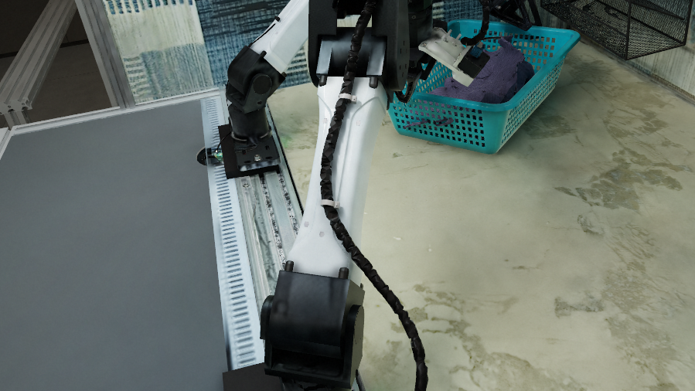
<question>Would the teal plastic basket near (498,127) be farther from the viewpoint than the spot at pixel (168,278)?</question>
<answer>Yes</answer>
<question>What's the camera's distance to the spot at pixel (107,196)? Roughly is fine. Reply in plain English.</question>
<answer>The z-distance from the camera to the spot at pixel (107,196) is 41 in.</answer>
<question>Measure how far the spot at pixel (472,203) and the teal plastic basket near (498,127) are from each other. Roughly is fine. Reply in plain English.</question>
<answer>In the real scene, the spot at pixel (472,203) and the teal plastic basket near (498,127) are separated by 6 in, point to point.</answer>
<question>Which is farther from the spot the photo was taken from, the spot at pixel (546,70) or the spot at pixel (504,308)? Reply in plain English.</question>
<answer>Comparing the spot at pixel (504,308) and the spot at pixel (546,70), the more distant object is the spot at pixel (546,70).</answer>
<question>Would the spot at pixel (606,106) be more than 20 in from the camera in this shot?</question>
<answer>Yes</answer>
